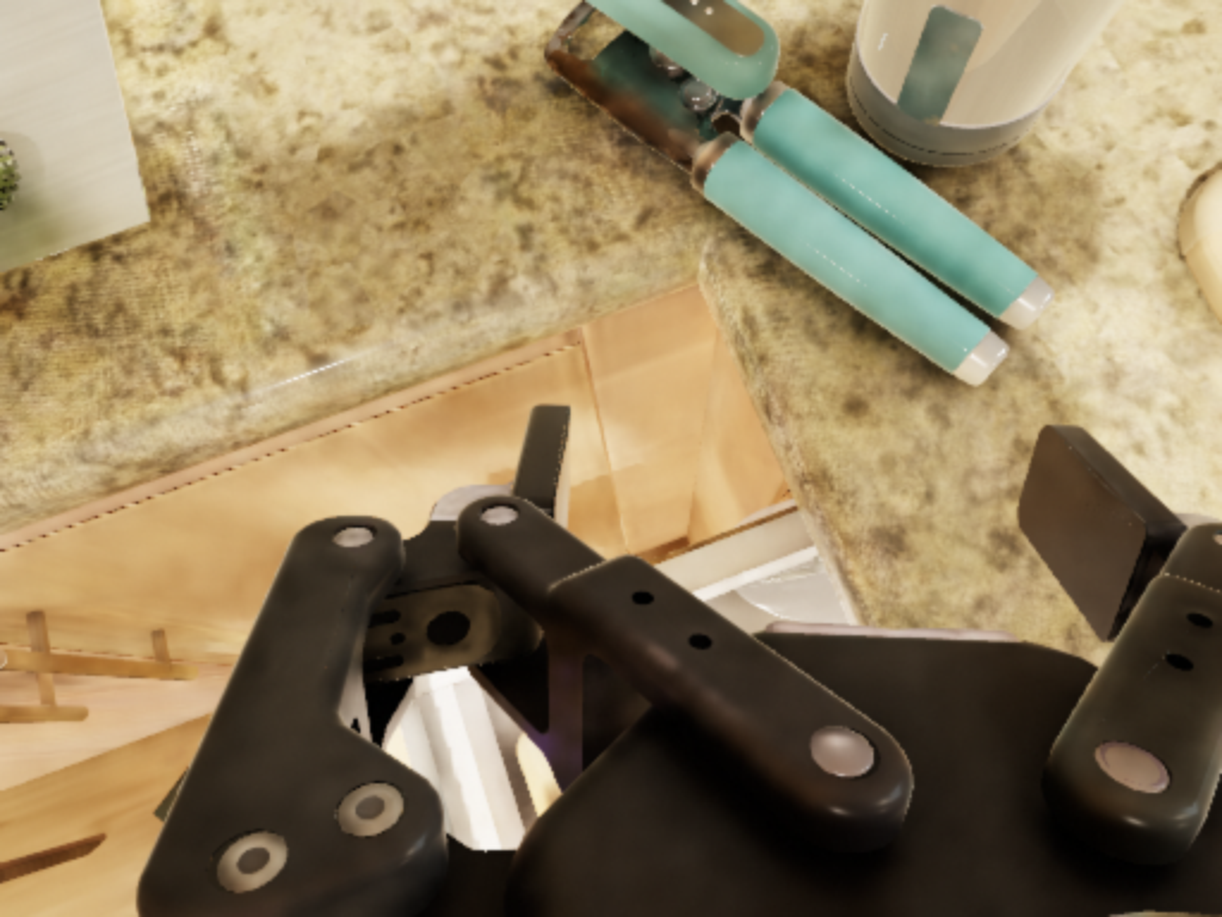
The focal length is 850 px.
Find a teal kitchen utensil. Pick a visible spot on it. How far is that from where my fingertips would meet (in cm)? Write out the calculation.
Where the fingertips would meet: at (787, 429), depth ≈ 17.2 cm
Teal kitchen utensil: at (686, 77), depth ≈ 32.4 cm
Ahead = object depth - fingertip depth = 32.4 - 17.2 = 15.2 cm
Right of the fingertips ≈ -0.7 cm
Down from the fingertips ≈ -14.0 cm
Total distance = √(ahead² + right² + down²) = √(15.2² + (-0.7)² + (-14.0)²) = 20.7 cm
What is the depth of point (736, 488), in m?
0.600
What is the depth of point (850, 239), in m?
0.292
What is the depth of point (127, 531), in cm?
44.8
